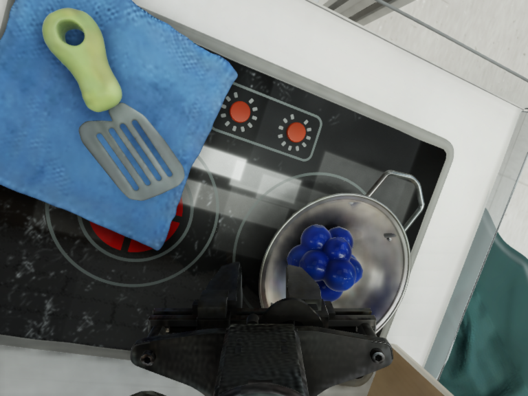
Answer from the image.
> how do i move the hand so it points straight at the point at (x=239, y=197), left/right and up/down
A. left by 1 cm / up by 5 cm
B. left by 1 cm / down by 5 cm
A
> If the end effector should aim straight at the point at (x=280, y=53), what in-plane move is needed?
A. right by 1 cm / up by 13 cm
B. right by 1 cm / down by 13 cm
A
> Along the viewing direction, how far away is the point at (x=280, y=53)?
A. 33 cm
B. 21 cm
B
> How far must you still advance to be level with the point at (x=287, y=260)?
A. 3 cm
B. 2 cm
B
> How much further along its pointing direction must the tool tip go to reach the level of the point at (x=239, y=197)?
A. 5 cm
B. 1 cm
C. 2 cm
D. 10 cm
C
